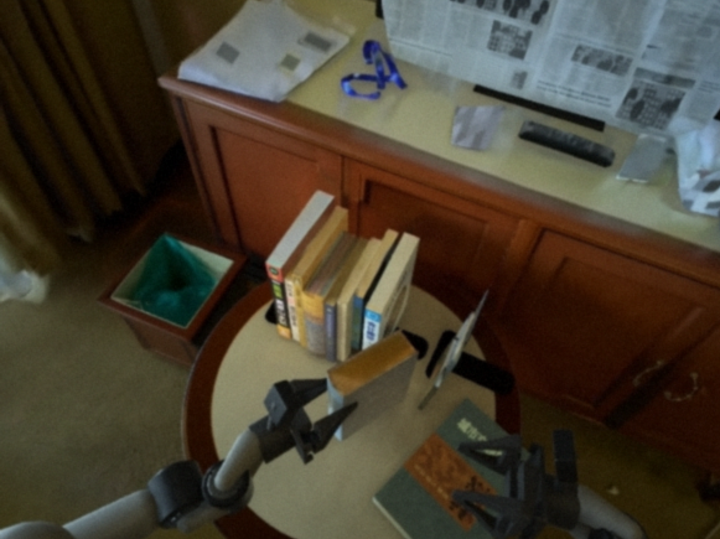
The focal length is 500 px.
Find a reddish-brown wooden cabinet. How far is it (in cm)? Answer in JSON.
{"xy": [611, 343], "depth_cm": 103.6}
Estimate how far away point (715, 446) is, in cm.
116.6
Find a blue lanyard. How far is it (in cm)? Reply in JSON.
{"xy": [371, 45], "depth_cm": 107.0}
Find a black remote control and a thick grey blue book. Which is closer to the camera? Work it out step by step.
Black remote control: pixel (592, 154), depth ≈ 90.1 cm
Thick grey blue book: pixel (377, 374), depth ≈ 70.4 cm
Comparison: 70.4 < 90.1
Answer: thick grey blue book
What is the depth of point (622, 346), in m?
1.03
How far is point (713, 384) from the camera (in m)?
1.01
